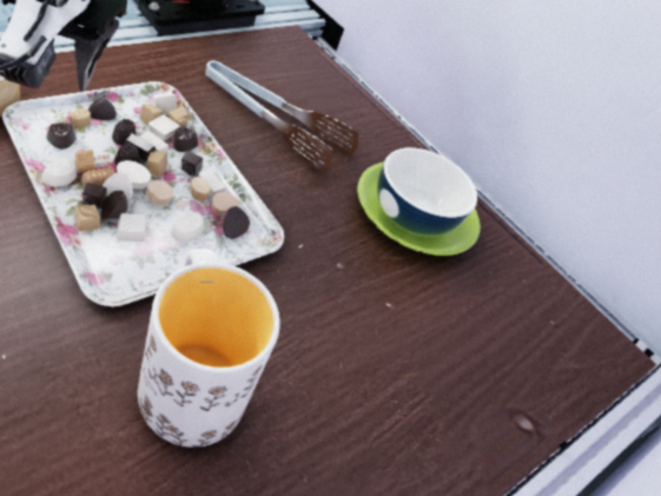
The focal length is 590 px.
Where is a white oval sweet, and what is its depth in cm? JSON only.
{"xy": [187, 223], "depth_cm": 60.2}
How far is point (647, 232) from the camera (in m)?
0.68
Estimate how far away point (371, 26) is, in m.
0.96
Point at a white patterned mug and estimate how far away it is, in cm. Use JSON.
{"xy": [212, 355], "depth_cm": 51.1}
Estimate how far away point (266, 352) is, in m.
0.40
